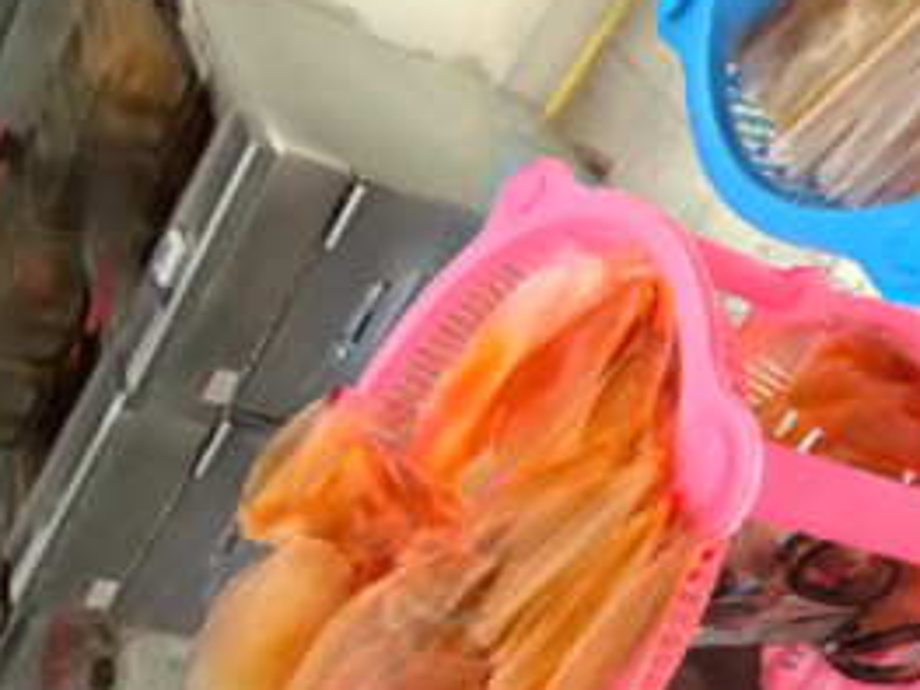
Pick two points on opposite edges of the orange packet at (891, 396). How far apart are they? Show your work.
Physical span ~ 4.4 cm
Opposite edges: (852, 455), (915, 361)
Apparent span = sqrt((915 - 852)**2 + (455 - 361)**2) = 113 px
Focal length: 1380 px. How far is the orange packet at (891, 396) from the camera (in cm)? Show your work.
Depth = focal length * physical span / apparent span = 1380 * 4.4 / 113 = 53.7 cm
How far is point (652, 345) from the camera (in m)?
0.427
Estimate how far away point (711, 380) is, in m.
0.404
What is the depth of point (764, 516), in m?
0.399
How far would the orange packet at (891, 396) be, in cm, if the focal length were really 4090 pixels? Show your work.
Depth = focal length * physical span / apparent span = 4090 * 4.4 / 113 = 159.3 cm
